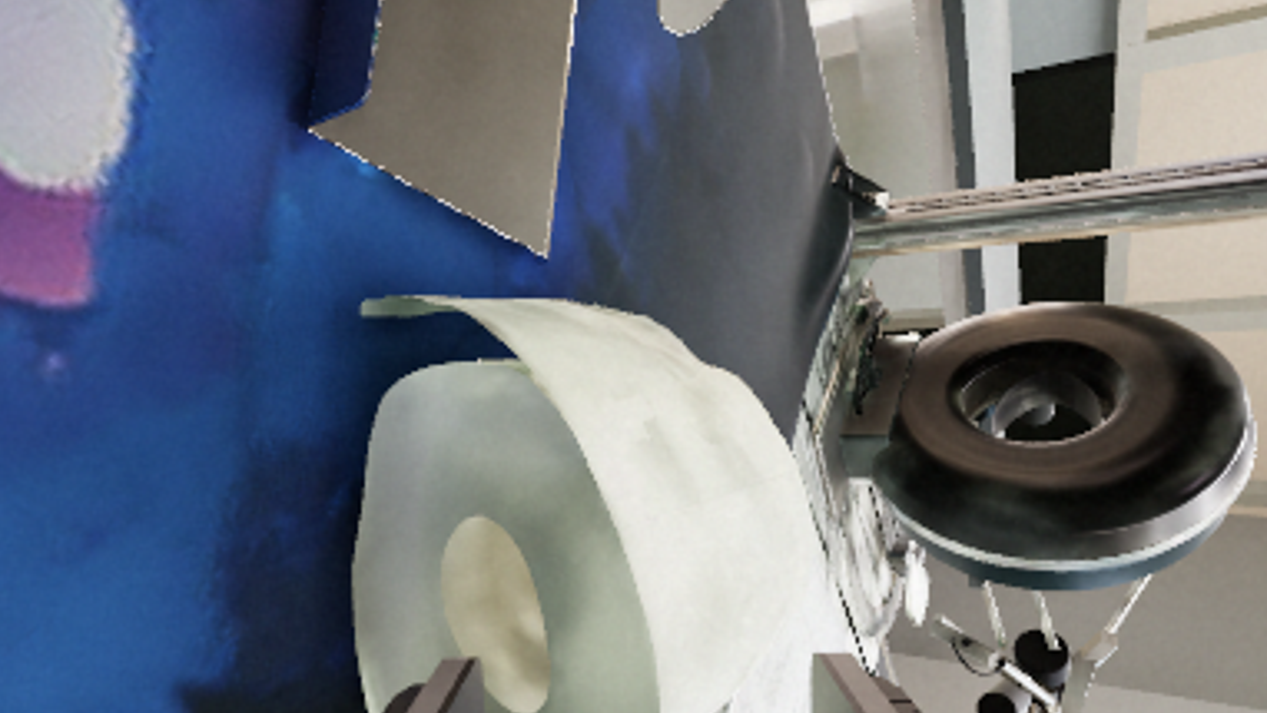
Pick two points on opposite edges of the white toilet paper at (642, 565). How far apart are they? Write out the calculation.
Real size ≈ 13.1 cm
Edge pixels: (355, 558), (808, 570)
Size in the image = √((808 − 355)² + (570 − 558)²) = 453 px
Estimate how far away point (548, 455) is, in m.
0.164
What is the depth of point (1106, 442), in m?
0.487
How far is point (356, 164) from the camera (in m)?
0.200
